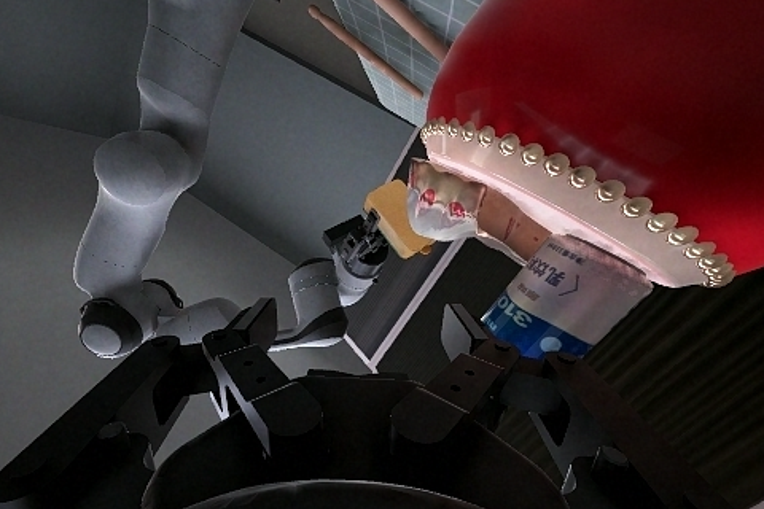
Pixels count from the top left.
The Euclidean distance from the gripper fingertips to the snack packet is 120 mm.
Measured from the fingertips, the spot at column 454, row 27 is 346 mm away.
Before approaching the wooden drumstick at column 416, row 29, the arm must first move 58 mm to the right and 229 mm up.
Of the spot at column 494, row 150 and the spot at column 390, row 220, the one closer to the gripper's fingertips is the spot at column 494, row 150.
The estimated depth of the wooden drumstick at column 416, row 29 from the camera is 332 mm.
